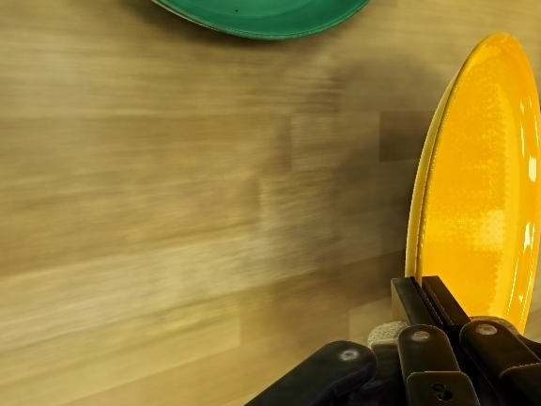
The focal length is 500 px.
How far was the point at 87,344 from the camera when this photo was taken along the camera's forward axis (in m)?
0.20

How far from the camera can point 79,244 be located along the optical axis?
0.19 metres

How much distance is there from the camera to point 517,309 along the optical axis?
0.28 metres

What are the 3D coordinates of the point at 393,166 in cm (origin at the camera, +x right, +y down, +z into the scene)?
(6.9, -2.0, 27.6)

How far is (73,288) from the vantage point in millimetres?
191

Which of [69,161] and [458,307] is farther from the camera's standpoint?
[69,161]

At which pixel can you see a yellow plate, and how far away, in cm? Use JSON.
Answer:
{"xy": [489, 106], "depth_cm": 22.4}

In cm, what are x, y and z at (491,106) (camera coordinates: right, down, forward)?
(10.3, -4.5, 22.7)

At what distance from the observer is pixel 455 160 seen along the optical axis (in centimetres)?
19.6

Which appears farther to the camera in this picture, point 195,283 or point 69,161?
point 195,283

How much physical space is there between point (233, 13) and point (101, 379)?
0.16m

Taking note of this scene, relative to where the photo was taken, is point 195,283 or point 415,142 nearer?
point 195,283

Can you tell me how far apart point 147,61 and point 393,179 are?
0.15 meters

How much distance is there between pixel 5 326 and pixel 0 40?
3.80 inches

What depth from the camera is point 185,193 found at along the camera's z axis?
0.21m

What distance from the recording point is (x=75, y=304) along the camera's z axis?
19.2 cm

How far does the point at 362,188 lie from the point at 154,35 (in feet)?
0.43

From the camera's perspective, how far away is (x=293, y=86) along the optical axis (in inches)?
9.11
